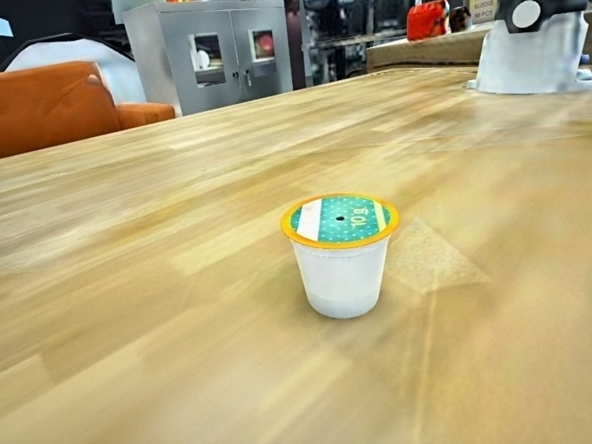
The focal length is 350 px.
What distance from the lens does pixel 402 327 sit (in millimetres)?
150

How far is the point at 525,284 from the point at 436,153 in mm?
205

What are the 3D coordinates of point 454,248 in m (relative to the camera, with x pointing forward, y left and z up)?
(0.197, -0.090, -0.015)

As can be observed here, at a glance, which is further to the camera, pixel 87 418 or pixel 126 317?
pixel 126 317

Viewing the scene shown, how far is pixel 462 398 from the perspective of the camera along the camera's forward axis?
11.9 cm

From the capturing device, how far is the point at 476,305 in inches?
6.17

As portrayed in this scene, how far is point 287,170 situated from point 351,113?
10.06 inches

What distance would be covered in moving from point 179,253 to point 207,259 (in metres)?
0.023

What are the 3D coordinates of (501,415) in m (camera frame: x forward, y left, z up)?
(0.113, -0.067, -0.063)

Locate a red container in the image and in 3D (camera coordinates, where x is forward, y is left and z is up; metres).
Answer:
(430,12), at (0.976, -0.378, 0.587)

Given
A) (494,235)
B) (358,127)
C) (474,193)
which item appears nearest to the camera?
(494,235)

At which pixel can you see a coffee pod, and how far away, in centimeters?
[346,280], 14.4 centimeters

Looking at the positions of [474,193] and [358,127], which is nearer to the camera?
[474,193]

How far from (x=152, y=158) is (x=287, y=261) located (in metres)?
0.308

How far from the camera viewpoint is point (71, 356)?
0.511 feet

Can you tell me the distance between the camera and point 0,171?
0.456 meters

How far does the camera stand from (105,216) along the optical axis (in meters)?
0.291

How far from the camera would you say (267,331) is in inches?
6.15

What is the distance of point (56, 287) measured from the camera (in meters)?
0.206
